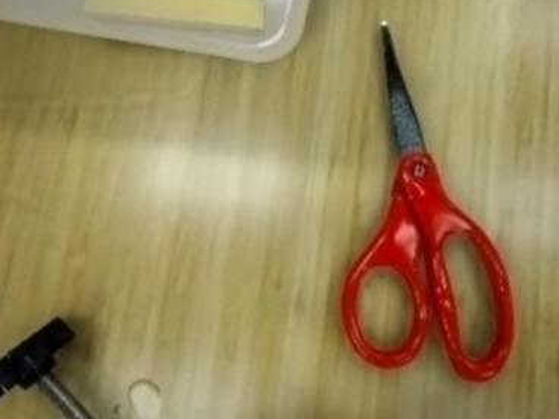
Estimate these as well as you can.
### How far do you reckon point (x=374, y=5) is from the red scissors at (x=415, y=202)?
Around 98 millimetres, point to point.

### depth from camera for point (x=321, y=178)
Roughly 187 millimetres.

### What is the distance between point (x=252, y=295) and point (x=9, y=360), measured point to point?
The distance is about 86 millimetres.

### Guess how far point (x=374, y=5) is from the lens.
That's 187 millimetres.

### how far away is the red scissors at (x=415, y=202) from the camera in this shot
Roughly 173 millimetres.

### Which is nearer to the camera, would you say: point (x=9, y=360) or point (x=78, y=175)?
That would be point (x=9, y=360).

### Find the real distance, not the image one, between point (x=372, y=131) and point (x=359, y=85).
23 millimetres or so.

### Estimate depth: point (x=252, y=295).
Close to 189 millimetres.

